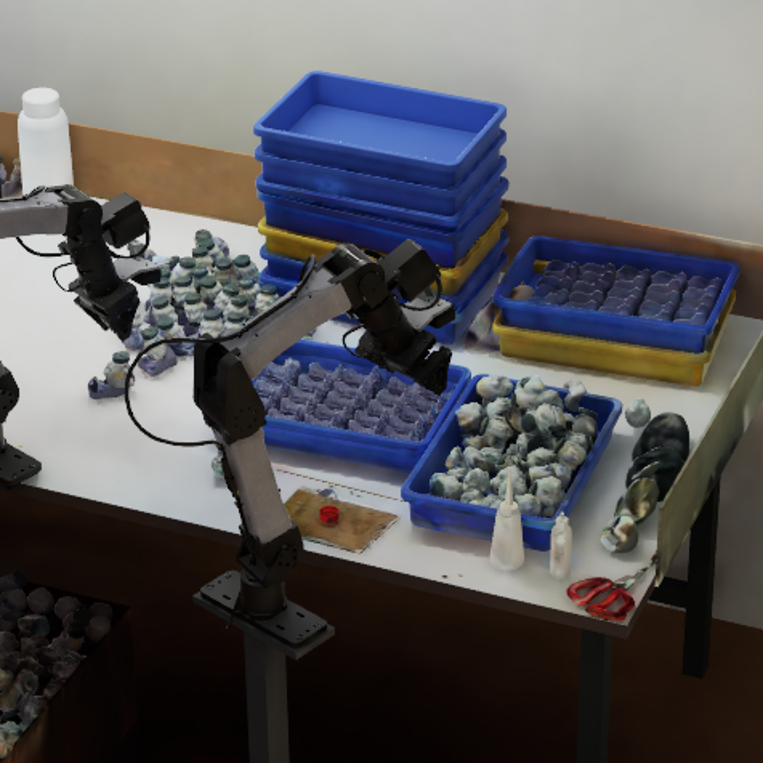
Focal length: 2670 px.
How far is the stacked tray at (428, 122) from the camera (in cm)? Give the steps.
Physical span: about 38.7 cm
Opposite edges: (271, 108), (487, 147)
Span in the image = sqrt((487 - 271)^2 + (147 - 108)^2) = 219 px
Depth = focal length * physical span / span in the image = 2670 * 38.7 / 219 = 471.8 cm
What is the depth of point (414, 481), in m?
4.099
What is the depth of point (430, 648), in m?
5.087
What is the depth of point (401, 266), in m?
3.740
